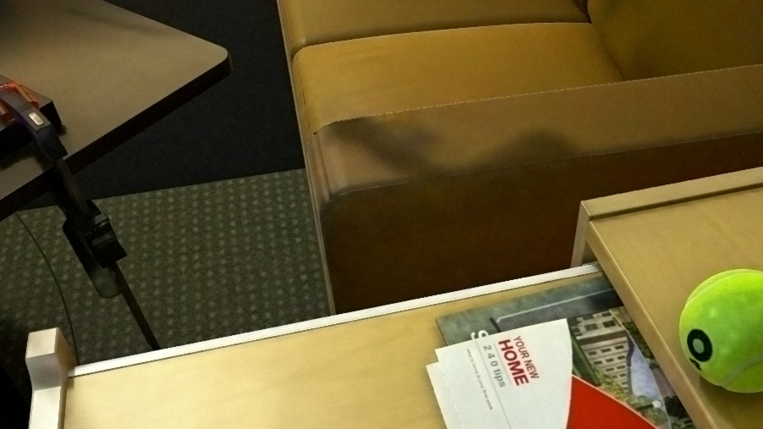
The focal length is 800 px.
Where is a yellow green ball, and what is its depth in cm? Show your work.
Position in the image: (738, 349)
Edges: (745, 269), (745, 392)
Size in the image = 392 - 269 = 123 px
Physical size ≈ 6.5 cm
Depth = focal length * physical size / size in the image = 800 * 6.5 / 123 = 42.3 cm
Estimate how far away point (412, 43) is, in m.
1.24
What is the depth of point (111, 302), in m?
1.50
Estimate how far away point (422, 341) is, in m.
0.52
